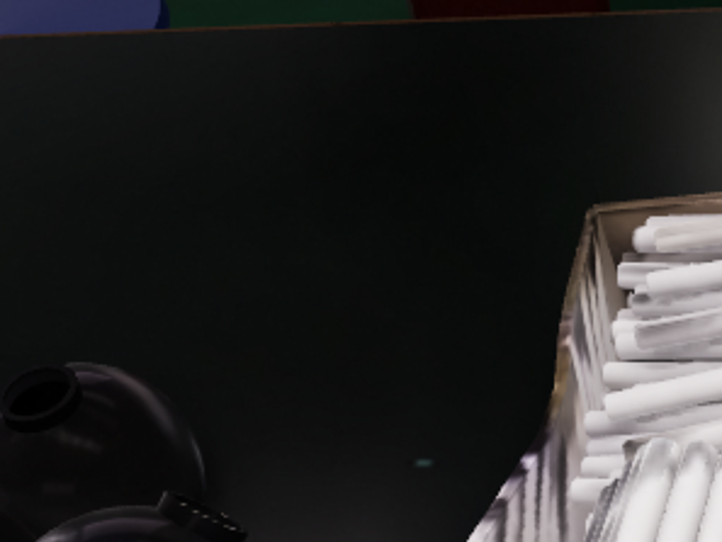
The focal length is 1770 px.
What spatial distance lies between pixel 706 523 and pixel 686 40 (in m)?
0.473

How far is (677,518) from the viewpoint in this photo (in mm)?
474

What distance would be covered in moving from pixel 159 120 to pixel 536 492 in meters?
0.400

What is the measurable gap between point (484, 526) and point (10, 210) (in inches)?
15.88

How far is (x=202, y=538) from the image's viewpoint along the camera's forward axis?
0.588m

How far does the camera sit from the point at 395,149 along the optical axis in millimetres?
877

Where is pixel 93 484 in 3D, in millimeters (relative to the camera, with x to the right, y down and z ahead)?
(-100, 80, 672)

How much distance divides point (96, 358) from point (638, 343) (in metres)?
0.274

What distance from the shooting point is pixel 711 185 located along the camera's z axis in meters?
0.806

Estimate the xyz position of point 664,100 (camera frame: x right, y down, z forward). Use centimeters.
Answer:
(14.9, -8.4, 86.4)

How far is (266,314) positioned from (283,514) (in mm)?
124

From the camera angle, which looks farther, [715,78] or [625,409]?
[715,78]

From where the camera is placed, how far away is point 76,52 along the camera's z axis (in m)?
1.008

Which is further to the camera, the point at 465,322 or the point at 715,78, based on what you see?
the point at 715,78

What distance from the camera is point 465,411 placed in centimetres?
72.6

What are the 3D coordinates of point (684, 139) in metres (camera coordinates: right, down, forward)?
(0.154, -0.063, 0.837)

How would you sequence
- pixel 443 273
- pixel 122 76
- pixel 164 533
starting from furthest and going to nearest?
1. pixel 122 76
2. pixel 443 273
3. pixel 164 533

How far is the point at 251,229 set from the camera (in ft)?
2.789

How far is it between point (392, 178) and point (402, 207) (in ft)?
0.081

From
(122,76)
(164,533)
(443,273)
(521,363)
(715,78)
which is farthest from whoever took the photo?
(122,76)

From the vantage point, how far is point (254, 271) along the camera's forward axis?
2.708 feet

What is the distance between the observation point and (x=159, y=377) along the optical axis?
781mm
